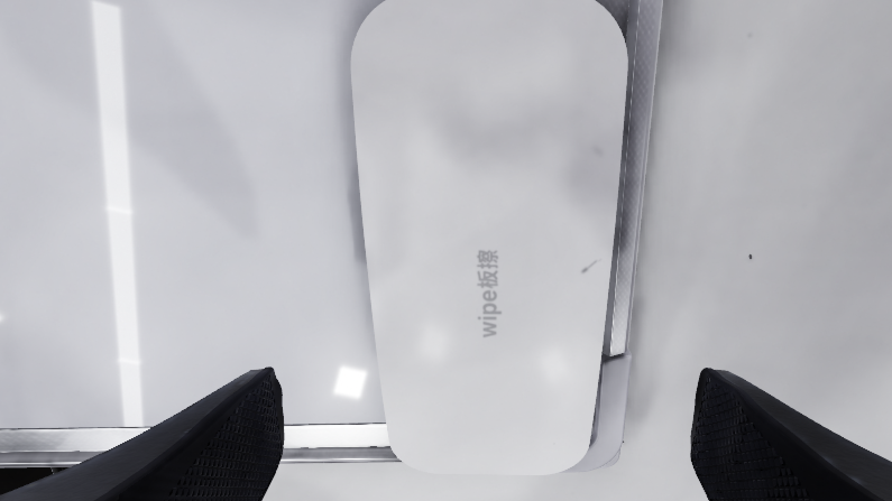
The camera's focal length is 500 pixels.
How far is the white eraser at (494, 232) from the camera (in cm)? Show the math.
Physical span ≈ 6.0 cm
Opposite edges: (363, 232), (614, 232)
Apparent span = 614 - 363 = 251 px
Depth = focal length × physical span / apparent span = 500 × 6.0 / 251 = 12.0 cm
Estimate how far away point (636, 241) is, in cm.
14.6
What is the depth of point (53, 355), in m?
0.17
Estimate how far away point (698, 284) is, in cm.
17.1
